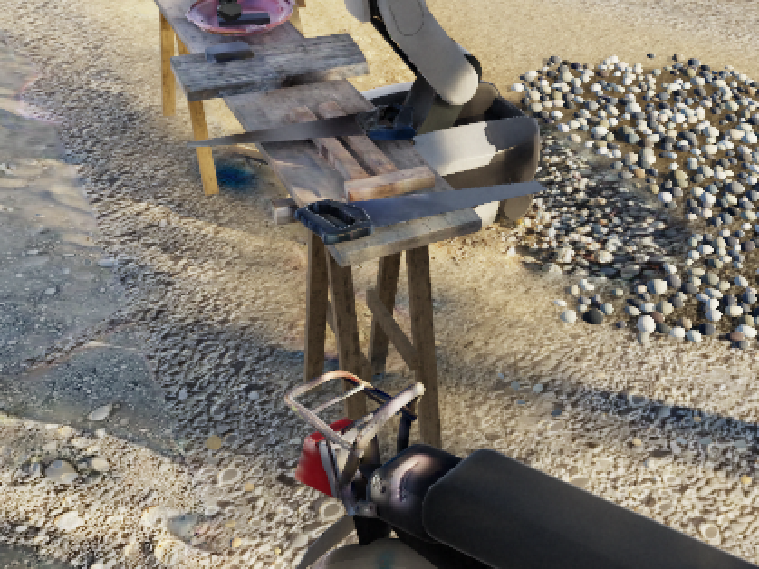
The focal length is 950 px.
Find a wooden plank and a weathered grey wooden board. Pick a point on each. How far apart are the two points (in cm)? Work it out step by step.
Wooden plank: pixel (408, 180), depth ≈ 200.2 cm
Weathered grey wooden board: pixel (343, 60), depth ≈ 246.8 cm
Gap in the image plane ≈ 42.1 cm
Depth gap = 246.8 - 200.2 = 46.6 cm
Distance = √(gap in the image plane² + depth gap²) = √(42.1² + 46.6²) = 62.8 cm
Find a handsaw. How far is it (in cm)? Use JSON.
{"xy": [366, 127], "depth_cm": 217.9}
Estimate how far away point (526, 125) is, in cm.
314.1
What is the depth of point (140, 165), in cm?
360.0
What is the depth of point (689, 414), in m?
2.599
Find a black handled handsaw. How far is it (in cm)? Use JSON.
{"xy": [365, 223], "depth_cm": 187.5}
